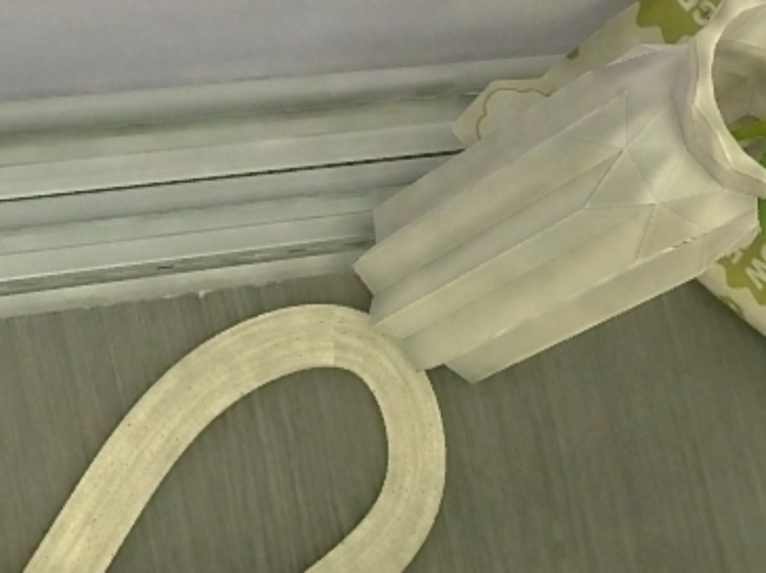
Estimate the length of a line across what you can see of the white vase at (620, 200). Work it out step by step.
Real span ≈ 7.8 cm
Endpoints: (559, 90), (670, 289)
Span in pixels = √((670 - 559)² + (289 - 90)²) = 228 px
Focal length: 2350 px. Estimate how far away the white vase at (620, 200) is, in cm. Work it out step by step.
Distance = focal length × real span / span in pixels = 2350 × 7.8 / 228 = 80.4 cm
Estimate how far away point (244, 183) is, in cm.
91.1
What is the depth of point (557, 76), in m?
0.97
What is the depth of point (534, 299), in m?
0.83
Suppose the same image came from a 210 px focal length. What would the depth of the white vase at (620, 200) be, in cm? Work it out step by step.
Distance = focal length × real span / span in pixels = 210 × 7.8 / 228 = 7.2 cm
